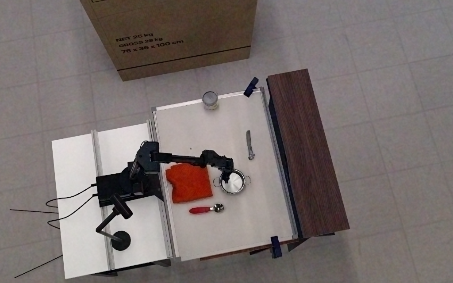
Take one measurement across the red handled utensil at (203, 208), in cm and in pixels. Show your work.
Physical size ~ 13.1 cm
Edges: (190, 209), (224, 207)
Apparent size = sqrt((224 - 190)**2 + (209 - 207)**2) = 34 px
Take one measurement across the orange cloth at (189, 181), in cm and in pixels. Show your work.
Physical size ~ 14.7 cm
Edges: (171, 185), (208, 177)
Apparent size = sqrt((208 - 171)**2 + (185 - 177)**2) = 38 px
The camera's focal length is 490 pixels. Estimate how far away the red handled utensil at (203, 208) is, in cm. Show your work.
Distance = focal length * physical size / apparent size = 490 * 13.1 / 34 = 188.8 cm
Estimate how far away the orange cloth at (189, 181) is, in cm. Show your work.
Distance = focal length * physical size / apparent size = 490 * 14.7 / 38 = 189.6 cm
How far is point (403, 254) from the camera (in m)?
2.57
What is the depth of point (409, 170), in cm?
269.8
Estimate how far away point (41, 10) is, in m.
3.02
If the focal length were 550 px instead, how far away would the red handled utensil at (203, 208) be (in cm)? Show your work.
Distance = focal length * physical size / apparent size = 550 * 13.1 / 34 = 211.9 cm
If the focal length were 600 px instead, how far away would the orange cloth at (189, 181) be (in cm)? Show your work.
Distance = focal length * physical size / apparent size = 600 * 14.7 / 38 = 232.1 cm
